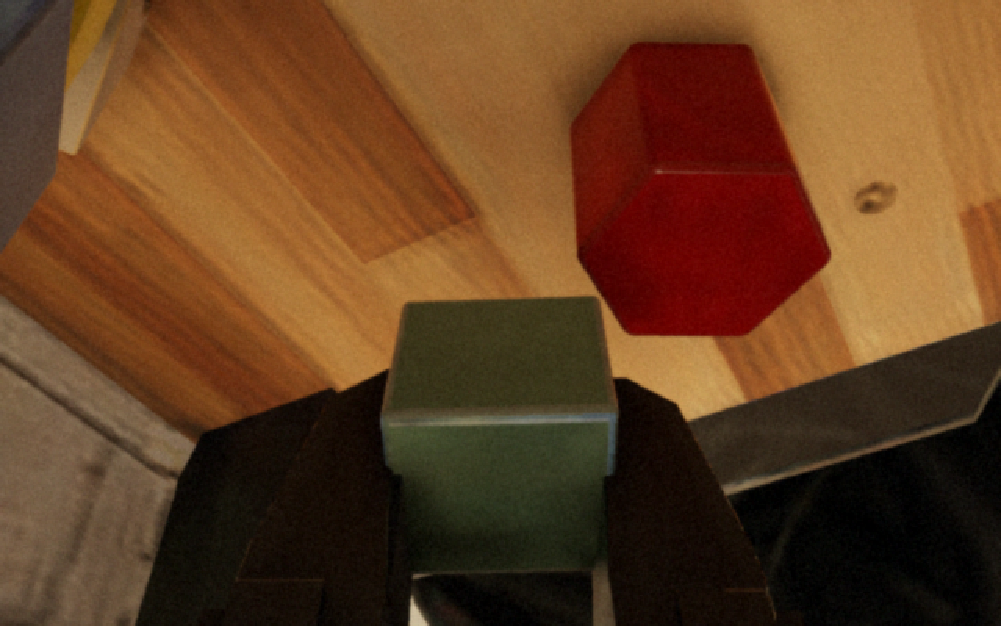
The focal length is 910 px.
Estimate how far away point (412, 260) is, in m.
0.204
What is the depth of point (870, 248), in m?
0.202
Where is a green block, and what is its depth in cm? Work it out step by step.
Position in the image: (512, 490)
Endpoints: (496, 299), (503, 572)
Apparent size = sqrt((503 - 496)**2 + (572 - 299)**2) = 273 px
Actual size ~ 3.8 cm
Distance from the camera = focal length * actual size / apparent size = 910 * 3.8 / 273 = 12.7 cm
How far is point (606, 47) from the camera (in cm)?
16.7
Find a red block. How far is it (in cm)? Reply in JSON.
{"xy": [703, 224], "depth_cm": 14.5}
